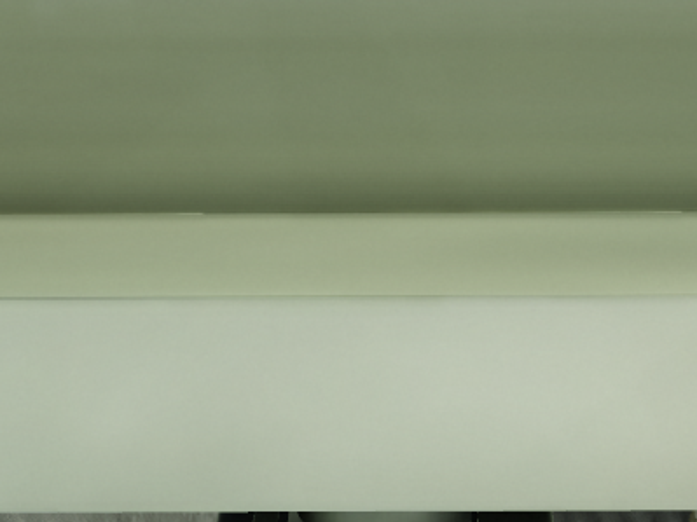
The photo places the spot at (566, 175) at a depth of 0.14 m.
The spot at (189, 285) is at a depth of 0.07 m.
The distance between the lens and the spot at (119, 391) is 0.07 m.
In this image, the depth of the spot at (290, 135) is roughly 0.14 m.
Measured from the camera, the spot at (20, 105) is 0.14 m away.
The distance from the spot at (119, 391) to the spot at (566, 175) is 0.08 m.
